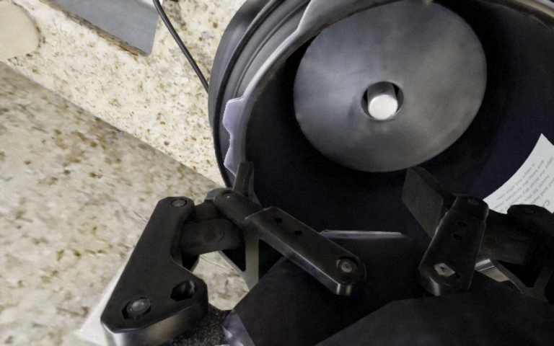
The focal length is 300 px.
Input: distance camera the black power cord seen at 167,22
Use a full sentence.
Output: In camera coordinates, the black power cord seen at 167,22 has a depth of 13.0 inches.
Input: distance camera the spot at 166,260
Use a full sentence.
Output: In camera coordinates, the spot at 166,260 has a depth of 3.3 inches.
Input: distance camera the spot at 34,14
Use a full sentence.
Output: In camera coordinates, the spot at 34,14 has a depth of 15.0 inches.
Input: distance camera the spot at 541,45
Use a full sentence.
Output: In camera coordinates, the spot at 541,45 has a depth of 6.4 inches.
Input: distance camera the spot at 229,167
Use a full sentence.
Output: In camera coordinates, the spot at 229,167 has a depth of 7.8 inches.
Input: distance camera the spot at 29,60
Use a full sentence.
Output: In camera coordinates, the spot at 29,60 has a depth of 16.7 inches.
